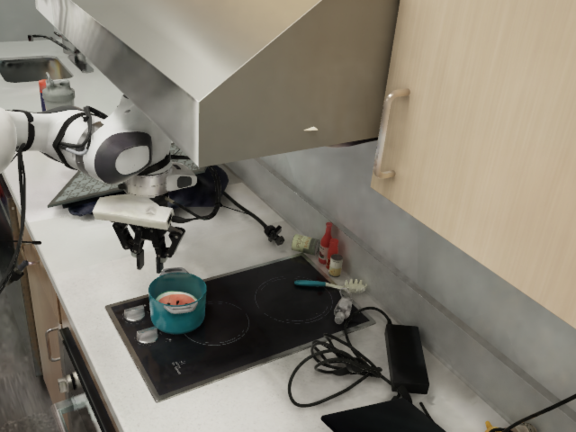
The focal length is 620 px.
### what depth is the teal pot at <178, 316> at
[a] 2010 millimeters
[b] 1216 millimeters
b

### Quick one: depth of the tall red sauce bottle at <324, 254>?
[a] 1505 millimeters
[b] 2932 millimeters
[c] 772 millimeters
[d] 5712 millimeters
a

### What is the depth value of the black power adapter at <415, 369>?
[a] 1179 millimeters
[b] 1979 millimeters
a

